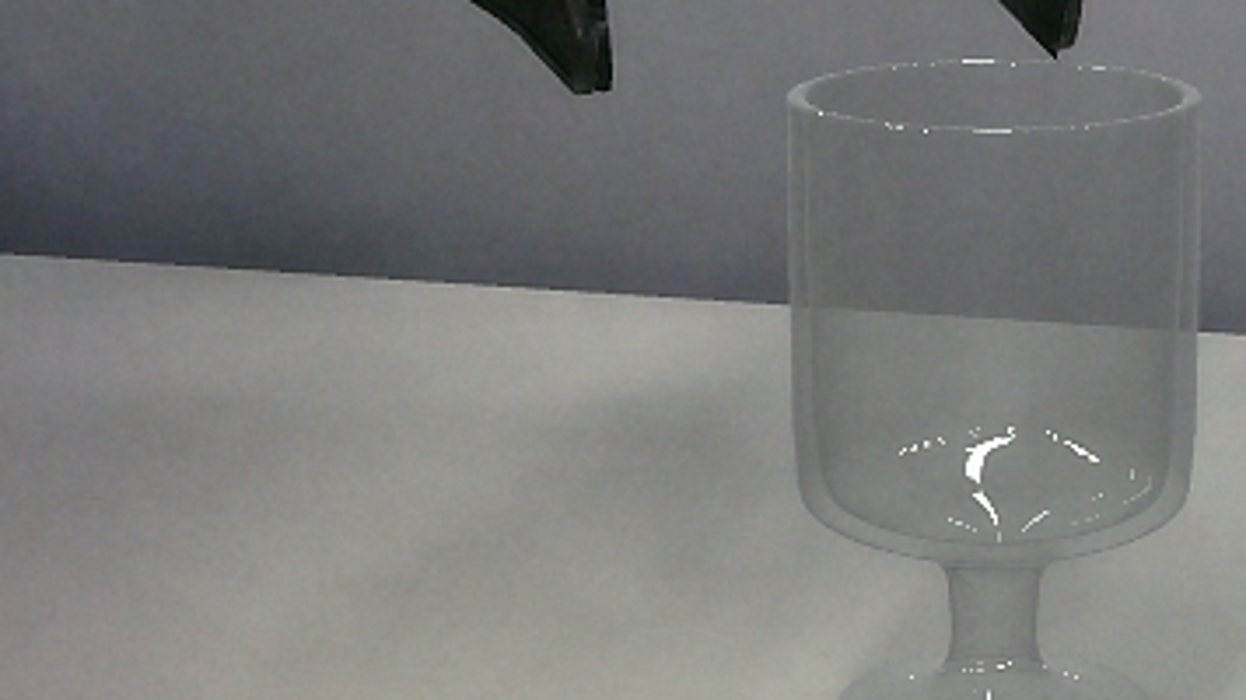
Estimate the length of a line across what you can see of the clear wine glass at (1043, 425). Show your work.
True size ≈ 6.7 cm
Edges: (791, 425), (1196, 425)
Size in pixels = 1196 - 791 = 405 px
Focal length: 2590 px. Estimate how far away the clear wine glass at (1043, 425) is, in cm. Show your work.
Distance = focal length × true size / size in pixels = 2590 × 6.7 / 405 = 42.8 cm
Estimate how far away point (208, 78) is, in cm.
85.3
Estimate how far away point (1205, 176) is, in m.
0.774
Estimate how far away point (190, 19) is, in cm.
84.8
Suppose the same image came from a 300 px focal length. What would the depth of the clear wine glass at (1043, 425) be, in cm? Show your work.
Distance = focal length × true size / size in pixels = 300 × 6.7 / 405 = 5.0 cm
